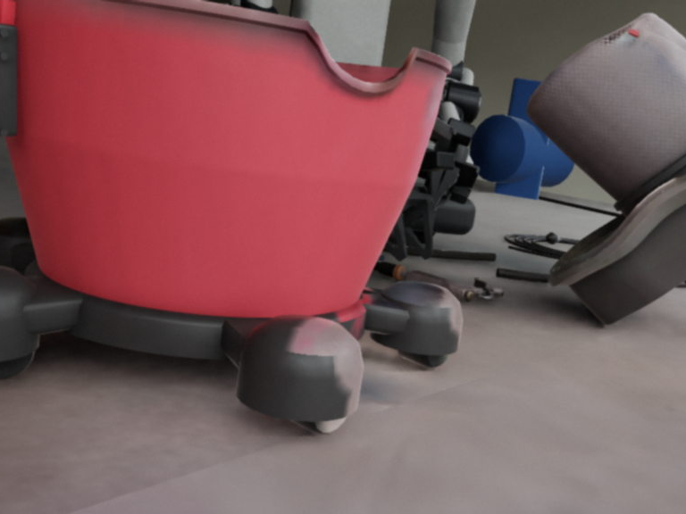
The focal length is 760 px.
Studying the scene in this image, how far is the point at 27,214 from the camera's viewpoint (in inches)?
22.29

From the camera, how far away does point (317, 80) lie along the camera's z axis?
47.5 centimetres

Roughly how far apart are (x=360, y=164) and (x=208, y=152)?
10.3cm

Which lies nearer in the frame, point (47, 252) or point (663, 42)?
point (47, 252)

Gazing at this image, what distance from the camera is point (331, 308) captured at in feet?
1.894

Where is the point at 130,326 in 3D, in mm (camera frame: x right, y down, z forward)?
(-141, 46, 518)

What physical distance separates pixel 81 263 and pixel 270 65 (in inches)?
7.48

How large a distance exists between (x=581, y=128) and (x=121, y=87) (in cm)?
60.4

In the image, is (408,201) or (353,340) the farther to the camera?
(408,201)

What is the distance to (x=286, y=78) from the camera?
1.534ft

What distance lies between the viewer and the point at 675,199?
0.770m

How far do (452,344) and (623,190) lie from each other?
401mm

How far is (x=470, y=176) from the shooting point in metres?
1.195

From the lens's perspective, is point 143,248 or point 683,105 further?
point 683,105

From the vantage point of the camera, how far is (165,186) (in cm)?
48.3

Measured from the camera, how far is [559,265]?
1.033m

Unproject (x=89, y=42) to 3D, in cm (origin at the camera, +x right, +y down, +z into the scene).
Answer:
(-15.1, -12.8, 46.6)
